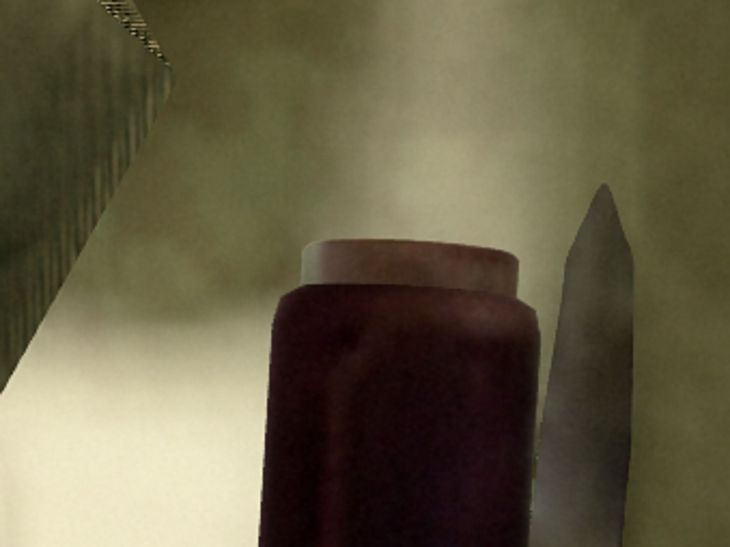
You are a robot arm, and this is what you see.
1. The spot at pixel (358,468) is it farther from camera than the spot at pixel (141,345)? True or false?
false
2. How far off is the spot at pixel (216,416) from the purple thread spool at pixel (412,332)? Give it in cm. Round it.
~7 cm
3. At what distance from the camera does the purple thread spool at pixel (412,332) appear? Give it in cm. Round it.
~8 cm
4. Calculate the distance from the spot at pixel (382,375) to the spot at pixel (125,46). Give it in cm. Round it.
~3 cm
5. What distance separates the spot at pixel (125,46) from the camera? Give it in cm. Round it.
~7 cm
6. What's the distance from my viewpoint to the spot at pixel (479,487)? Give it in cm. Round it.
~8 cm
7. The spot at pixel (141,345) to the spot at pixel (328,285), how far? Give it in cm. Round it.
~7 cm
